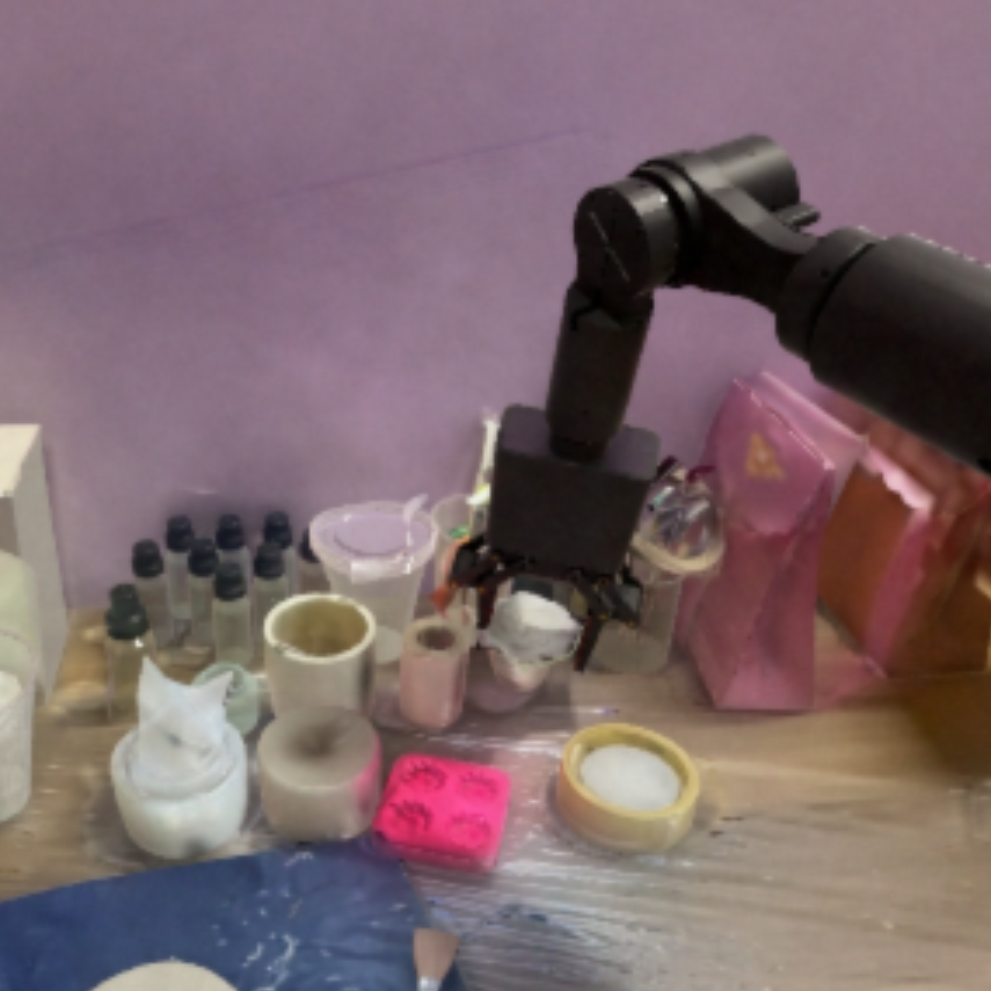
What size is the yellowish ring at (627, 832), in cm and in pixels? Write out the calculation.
Physical size ~ 8.7 cm
Opposite edges: (559, 776), (695, 803)
Size in pixels = sqrt((695 - 559)**2 + (803 - 776)**2) = 139 px
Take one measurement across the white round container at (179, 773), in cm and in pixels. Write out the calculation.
Physical size ~ 10.6 cm
Opposite edges: (179, 685), (179, 858)
Size in pixels = 858 - 685 = 173 px
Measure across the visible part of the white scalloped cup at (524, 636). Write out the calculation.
Physical size ~ 6.6 cm
Opposite edges: (493, 667), (556, 605)
Size in pixels = sqrt((556 - 493)**2 + (667 - 605)**2) = 88 px
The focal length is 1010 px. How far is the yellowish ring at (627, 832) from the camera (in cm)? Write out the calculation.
Depth = focal length * physical size / size in pixels = 1010 * 8.7 / 139 = 63.2 cm
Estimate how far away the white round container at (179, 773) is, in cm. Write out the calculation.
Depth = focal length * physical size / size in pixels = 1010 * 10.6 / 173 = 61.9 cm
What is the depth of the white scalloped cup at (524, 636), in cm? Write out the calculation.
Depth = focal length * physical size / size in pixels = 1010 * 6.6 / 88 = 75.8 cm
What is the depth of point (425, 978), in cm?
56.0
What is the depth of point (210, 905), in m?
0.605
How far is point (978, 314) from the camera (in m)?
0.379
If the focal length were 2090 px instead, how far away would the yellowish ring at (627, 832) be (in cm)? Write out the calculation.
Depth = focal length * physical size / size in pixels = 2090 * 8.7 / 139 = 130.8 cm
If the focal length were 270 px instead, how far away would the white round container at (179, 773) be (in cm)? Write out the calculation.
Depth = focal length * physical size / size in pixels = 270 * 10.6 / 173 = 16.5 cm
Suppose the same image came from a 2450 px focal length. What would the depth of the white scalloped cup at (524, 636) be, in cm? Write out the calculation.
Depth = focal length * physical size / size in pixels = 2450 * 6.6 / 88 = 183.8 cm
